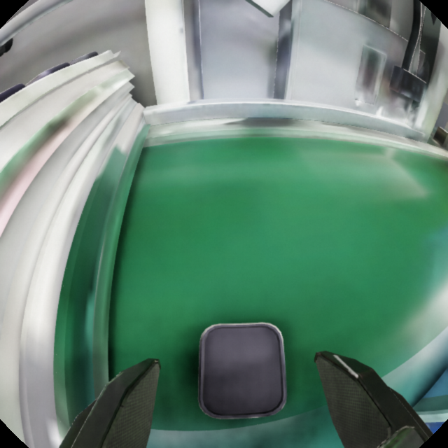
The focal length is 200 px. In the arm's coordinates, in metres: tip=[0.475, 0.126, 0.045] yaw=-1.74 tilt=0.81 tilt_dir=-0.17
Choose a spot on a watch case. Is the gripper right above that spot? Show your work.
Watch case: at (238, 360)
Going straight down, the gripper lands at: (239, 367)
Error right in the image ~ -0.001 m
Error up in the image ~ 0.003 m
Image right, in the arm's axes = (cos(yaw), sin(yaw)) = (cos(-1.74), sin(-1.74)) = (-0.168, -0.986)
Image up, in the arm's axes = (-sin(yaw), cos(yaw)) = (0.986, -0.168)
Move = error right * image right + error up * image up = -0.001 * (-0.168, -0.986) + 0.003 * (0.986, -0.168) = (0.003, 0.000) m
New position = tip + move = (0.475, 0.126) + (0.003, 0.000) = (0.478, 0.126) m
Length of the move = sqrt(0.003**2 + 0.000**2) = 0.003 m
Lined up (within 0.02 m)? 0.003 < 0.02, so yes
